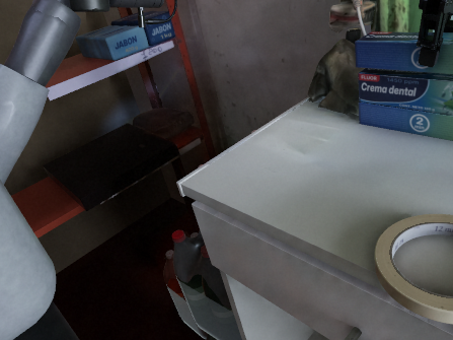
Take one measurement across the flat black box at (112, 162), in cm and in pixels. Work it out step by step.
Actual size ≈ 35.3 cm
Endpoints: (62, 189), (161, 137)
Apparent size = √((161 − 62)² + (189 − 137)²) = 112 px
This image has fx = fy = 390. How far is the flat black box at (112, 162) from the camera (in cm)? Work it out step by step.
Depth = focal length × actual size / apparent size = 390 × 35.3 / 112 = 122.9 cm
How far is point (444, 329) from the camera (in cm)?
28.8
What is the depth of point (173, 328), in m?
1.446
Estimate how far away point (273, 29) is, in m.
1.093
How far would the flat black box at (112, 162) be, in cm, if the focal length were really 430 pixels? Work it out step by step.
Depth = focal length × actual size / apparent size = 430 × 35.3 / 112 = 135.5 cm
